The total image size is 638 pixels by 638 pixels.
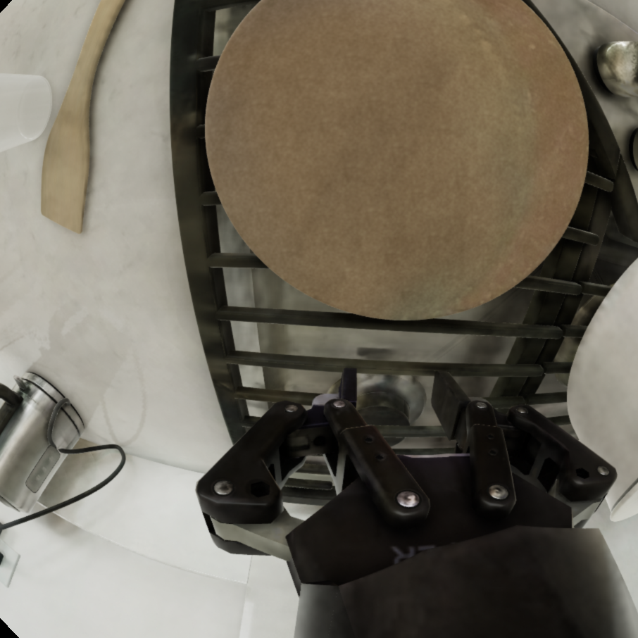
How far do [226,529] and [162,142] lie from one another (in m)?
0.21

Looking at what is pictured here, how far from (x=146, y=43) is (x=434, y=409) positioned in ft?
0.97

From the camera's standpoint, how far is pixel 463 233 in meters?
0.13

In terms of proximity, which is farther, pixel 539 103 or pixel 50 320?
pixel 50 320

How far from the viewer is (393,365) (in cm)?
19.5

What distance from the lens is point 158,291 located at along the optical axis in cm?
23.1

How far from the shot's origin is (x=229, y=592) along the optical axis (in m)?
0.27

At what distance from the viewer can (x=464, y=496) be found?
7.2cm

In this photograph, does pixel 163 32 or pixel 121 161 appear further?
pixel 121 161

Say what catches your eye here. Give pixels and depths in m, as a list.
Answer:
- brown round board [381, 185]: 0.125 m
- steel kettle [22, 415]: 0.279 m
- wooden utensil [58, 203]: 0.187 m

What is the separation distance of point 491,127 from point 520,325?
0.13m

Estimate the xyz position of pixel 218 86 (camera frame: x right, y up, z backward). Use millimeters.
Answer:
(-45, 100, -104)

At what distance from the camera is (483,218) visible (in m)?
0.13

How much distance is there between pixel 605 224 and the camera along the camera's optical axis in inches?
5.28

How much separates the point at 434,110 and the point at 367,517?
0.15m

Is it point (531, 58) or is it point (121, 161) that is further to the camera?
point (121, 161)

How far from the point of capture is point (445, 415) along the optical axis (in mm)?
140

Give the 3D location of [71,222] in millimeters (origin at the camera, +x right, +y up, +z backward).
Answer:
(-211, 80, -197)
